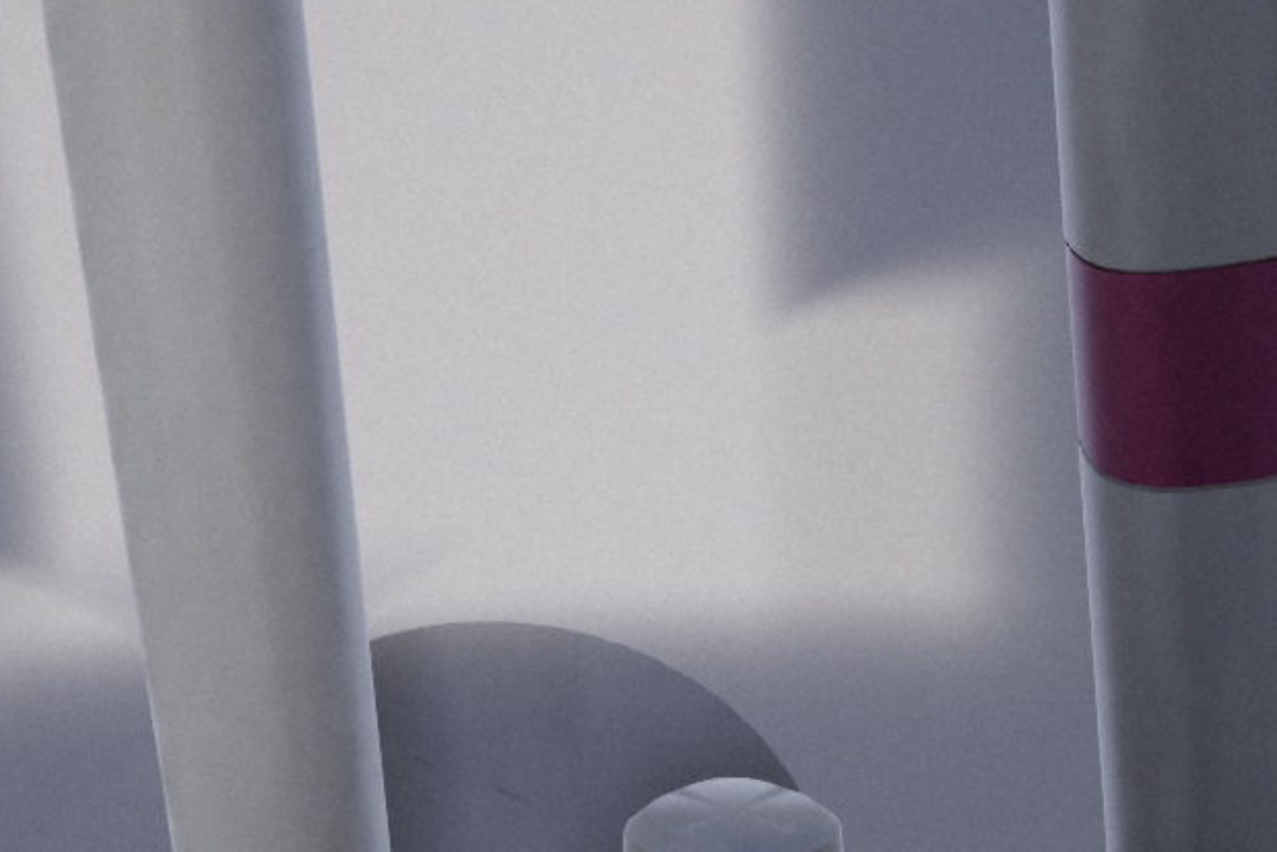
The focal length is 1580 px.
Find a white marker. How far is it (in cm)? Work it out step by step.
Location: (250, 760)
Opposite edges: (148, 700), (373, 677)
Size in the image = sqrt((373 - 148)^2 + (700 - 677)^2) = 226 px
True size: about 1.3 cm
Distance from the camera = focal length * true size / size in the image = 1580 * 1.3 / 226 = 9.1 cm
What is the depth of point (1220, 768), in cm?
9.0
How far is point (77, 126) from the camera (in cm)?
8.1
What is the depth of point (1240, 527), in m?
0.09
